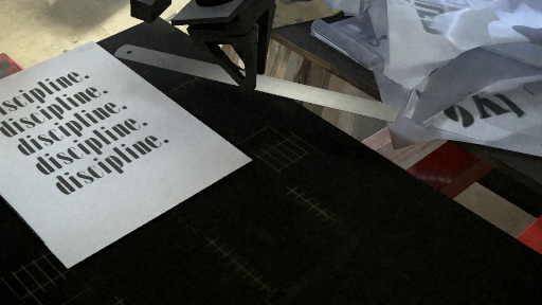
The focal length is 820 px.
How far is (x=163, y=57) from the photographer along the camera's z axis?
0.887 m

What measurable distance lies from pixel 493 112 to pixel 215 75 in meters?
0.295

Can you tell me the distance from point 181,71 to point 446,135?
0.927ft

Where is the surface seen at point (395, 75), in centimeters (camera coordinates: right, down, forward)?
(12.8, -7.9, 84.6)

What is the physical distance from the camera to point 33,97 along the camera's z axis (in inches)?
35.52

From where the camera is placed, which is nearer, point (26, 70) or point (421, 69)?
point (421, 69)

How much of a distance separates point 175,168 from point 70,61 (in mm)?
234

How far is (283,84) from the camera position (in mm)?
842

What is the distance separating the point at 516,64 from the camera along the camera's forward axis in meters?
0.935

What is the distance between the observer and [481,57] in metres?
0.946

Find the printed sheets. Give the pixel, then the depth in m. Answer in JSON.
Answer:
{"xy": [432, 47], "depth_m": 0.871}

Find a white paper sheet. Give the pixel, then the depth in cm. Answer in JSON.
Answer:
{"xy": [120, 177], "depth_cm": 80.2}

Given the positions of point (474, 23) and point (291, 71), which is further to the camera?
point (291, 71)

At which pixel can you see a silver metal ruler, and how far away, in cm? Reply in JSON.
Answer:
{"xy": [264, 81], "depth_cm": 84.8}

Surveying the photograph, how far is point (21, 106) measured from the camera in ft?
2.922

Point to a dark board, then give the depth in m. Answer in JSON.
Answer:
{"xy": [344, 70], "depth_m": 0.944}

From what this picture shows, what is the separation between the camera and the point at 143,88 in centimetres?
91.3

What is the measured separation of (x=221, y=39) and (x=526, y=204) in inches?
37.24

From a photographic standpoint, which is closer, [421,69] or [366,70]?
[421,69]

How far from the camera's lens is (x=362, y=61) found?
93.6 cm

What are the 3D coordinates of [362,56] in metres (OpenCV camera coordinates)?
(0.104, -0.109, 0.935)
